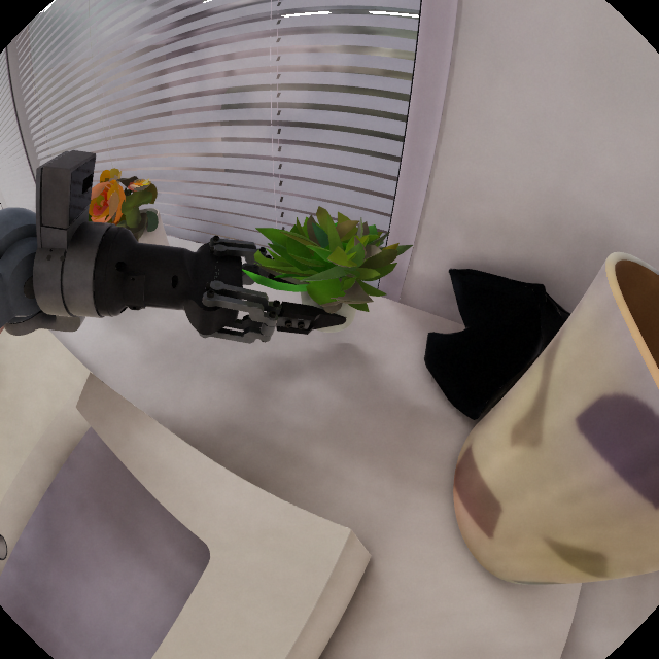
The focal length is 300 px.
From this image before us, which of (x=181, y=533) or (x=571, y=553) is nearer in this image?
(x=571, y=553)

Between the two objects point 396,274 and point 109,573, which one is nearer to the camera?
point 109,573

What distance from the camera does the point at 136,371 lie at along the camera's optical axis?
0.863ft

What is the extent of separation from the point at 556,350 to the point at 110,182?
49.3 centimetres

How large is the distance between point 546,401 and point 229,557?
18.4 centimetres

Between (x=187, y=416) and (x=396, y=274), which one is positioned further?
(x=396, y=274)

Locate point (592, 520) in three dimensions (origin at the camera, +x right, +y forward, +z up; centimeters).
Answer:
(11.1, 7.0, -8.0)

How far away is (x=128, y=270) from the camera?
171 mm

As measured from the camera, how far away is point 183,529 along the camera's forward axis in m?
0.156

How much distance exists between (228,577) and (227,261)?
22.4 centimetres

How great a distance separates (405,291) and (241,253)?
7.95 inches

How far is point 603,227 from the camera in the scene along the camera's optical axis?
18.6 centimetres

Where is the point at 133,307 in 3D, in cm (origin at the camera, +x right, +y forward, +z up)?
(-14.8, 18.9, 1.7)

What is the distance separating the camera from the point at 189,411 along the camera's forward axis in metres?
0.241

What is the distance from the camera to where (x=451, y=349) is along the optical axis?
0.258 metres

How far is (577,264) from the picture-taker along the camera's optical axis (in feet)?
0.741

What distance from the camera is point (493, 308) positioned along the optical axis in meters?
0.252
